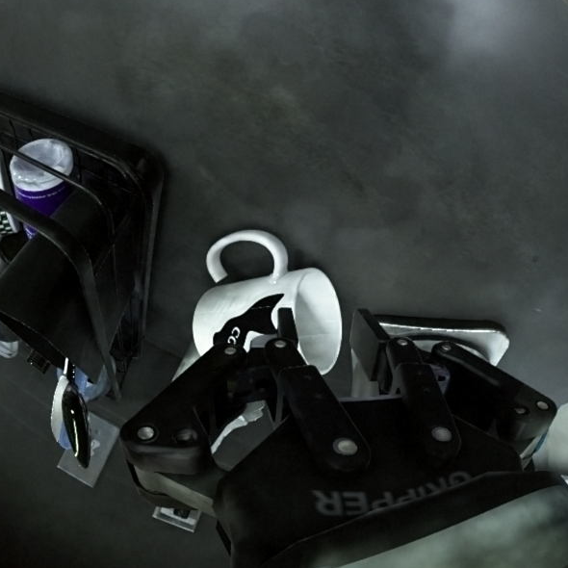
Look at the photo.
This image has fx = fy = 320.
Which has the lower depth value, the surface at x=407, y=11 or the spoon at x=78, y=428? I'd say the surface at x=407, y=11.
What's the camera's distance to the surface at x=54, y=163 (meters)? Approximately 0.169 m.
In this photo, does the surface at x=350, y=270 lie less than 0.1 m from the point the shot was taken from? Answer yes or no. no
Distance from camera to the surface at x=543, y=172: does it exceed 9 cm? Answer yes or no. yes
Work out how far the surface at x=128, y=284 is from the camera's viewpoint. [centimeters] Depth: 27.7 cm.
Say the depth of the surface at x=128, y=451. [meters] The surface at x=128, y=451 sits about 0.065 m away.
